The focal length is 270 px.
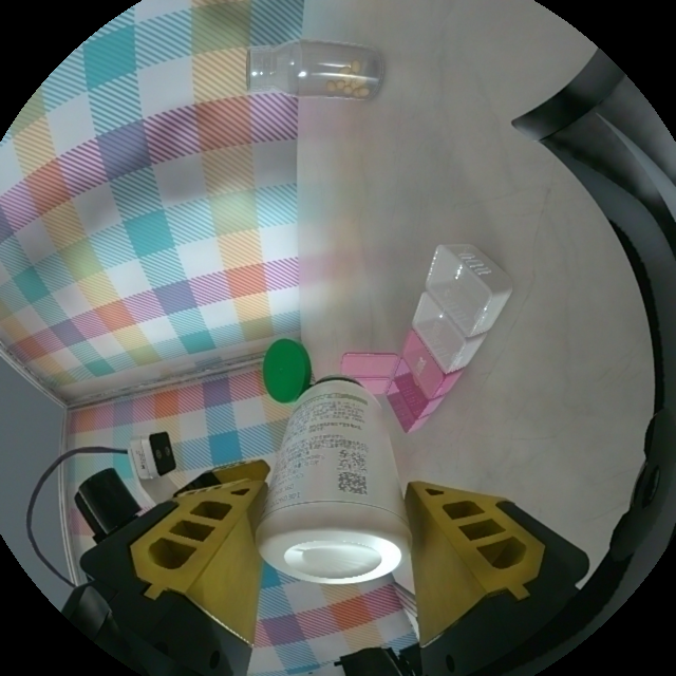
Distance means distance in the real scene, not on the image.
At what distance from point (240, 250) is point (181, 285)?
0.520 ft

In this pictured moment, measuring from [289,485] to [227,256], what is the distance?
1.757 ft

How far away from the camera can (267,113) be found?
0.315 metres

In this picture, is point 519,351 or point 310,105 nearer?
point 519,351

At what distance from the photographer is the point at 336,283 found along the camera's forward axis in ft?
1.156

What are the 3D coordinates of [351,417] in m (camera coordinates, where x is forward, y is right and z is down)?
(0.102, 0.005, 0.031)

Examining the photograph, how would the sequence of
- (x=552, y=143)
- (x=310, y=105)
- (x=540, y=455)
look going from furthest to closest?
(x=310, y=105)
(x=540, y=455)
(x=552, y=143)

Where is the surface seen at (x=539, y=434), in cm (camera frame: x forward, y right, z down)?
(10.0, 9.8, 4.7)

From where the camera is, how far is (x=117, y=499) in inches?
6.82

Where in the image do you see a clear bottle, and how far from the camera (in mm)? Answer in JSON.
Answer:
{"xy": [359, 71], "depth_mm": 120}

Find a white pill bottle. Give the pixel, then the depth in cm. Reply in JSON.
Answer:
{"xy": [318, 474], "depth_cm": 7.2}

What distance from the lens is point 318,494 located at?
0.210 ft

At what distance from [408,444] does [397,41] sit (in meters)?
0.341

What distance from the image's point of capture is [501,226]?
0.327ft

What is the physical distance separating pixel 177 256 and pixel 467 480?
581 mm

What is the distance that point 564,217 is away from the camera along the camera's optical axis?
68 mm

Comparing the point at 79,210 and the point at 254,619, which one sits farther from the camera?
the point at 79,210

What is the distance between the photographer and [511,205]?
3.54 inches

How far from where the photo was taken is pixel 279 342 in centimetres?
16.1
